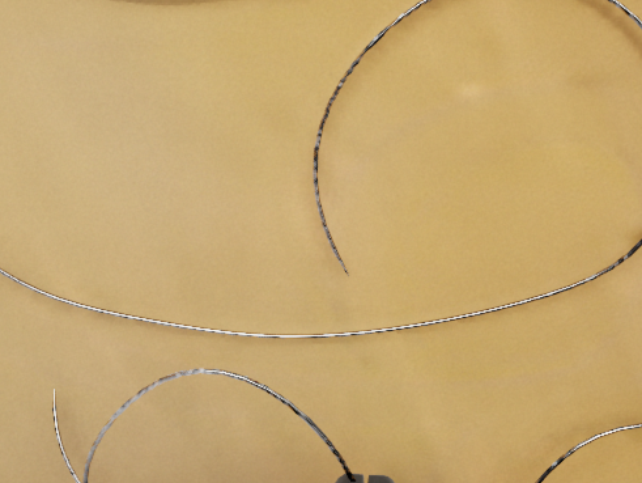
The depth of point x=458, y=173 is 122 millimeters.
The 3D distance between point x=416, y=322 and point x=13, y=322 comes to 65 millimeters.
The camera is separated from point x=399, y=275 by 129 millimeters.
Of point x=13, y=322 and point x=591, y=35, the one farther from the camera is point x=13, y=322.
